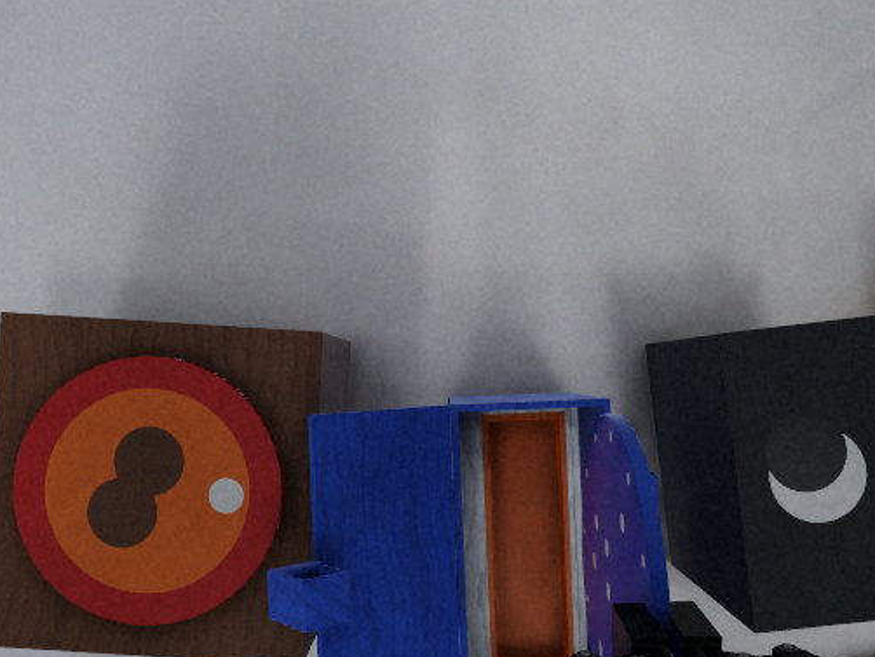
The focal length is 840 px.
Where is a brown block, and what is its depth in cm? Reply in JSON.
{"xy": [274, 358], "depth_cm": 28.9}
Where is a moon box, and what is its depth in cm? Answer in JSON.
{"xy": [759, 514], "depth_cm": 27.9}
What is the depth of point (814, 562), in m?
0.278
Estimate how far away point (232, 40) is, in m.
0.381
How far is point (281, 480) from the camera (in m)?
0.285
